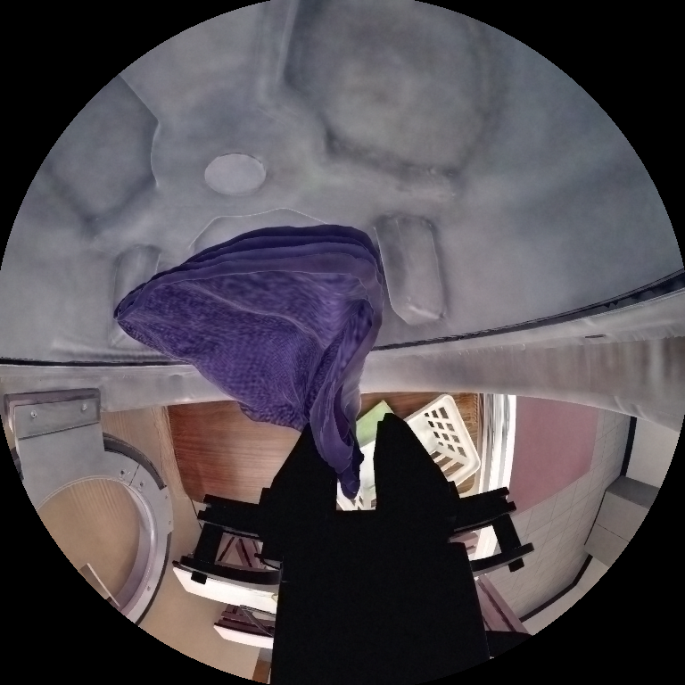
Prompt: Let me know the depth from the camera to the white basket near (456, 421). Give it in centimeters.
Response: Roughly 21.8 cm from the viewpoint.

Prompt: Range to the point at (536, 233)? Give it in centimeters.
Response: 6.1 cm, roughly.

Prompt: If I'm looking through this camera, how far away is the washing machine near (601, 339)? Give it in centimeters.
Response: 4.5 cm, roughly.

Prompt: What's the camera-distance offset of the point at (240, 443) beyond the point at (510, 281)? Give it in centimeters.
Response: Depth difference is 19.2 cm.

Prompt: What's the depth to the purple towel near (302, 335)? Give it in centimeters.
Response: 7.9 cm.

